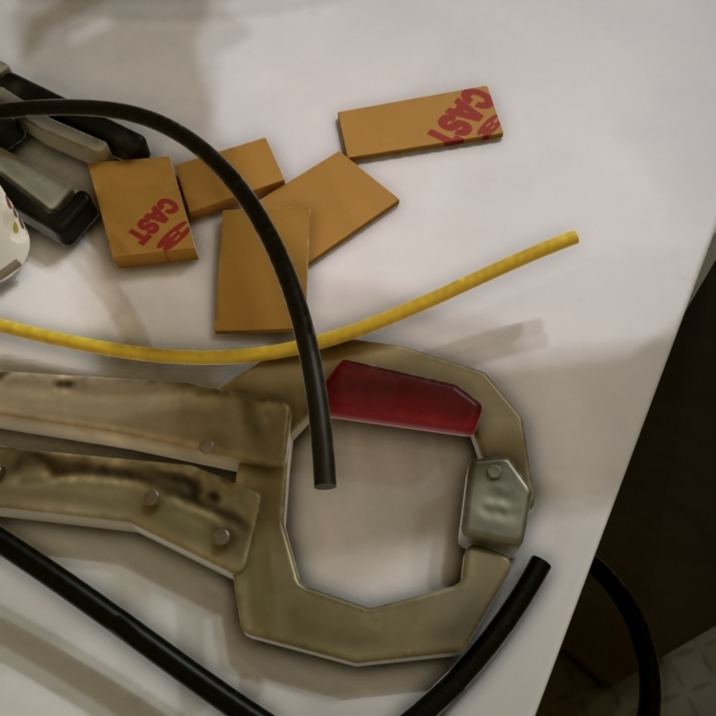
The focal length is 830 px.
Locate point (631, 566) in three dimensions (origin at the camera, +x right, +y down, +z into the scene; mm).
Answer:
(226, 172, 687)

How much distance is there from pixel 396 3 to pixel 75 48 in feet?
0.575

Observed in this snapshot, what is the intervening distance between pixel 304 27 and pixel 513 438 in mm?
264

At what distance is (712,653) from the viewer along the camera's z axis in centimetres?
98.8

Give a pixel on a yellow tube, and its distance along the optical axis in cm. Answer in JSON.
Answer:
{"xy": [157, 354], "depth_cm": 33.5}

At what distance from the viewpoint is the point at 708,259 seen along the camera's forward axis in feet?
4.136

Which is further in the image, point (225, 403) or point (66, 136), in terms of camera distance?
point (66, 136)

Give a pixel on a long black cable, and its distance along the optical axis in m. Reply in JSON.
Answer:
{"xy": [203, 683], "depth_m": 0.268}

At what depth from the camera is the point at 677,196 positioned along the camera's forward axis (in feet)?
1.263

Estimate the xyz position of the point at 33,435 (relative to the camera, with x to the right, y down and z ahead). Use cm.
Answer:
(-13.2, 3.1, 33.7)

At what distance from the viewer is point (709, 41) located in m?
0.433

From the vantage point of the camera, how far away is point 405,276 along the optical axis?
369 mm

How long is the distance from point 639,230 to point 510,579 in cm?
17.2

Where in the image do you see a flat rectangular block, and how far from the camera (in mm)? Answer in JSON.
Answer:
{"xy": [407, 128], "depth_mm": 406}

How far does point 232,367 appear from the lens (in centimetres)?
34.9

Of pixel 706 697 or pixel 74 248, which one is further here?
pixel 706 697

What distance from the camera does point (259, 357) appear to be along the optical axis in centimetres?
33.1

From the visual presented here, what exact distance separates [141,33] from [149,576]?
0.297 metres

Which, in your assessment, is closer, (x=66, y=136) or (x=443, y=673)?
(x=443, y=673)

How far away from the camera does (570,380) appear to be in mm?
341
